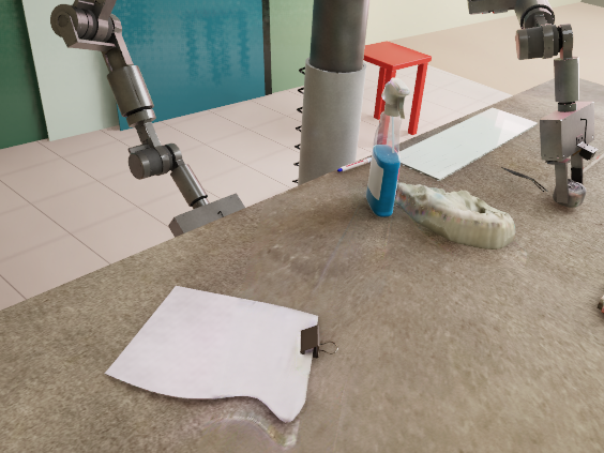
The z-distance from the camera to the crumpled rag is 115 cm.
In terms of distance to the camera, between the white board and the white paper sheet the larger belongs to the white board.
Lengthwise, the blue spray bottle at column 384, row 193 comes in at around 20 cm.
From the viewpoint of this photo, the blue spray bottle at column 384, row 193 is 119 cm away.
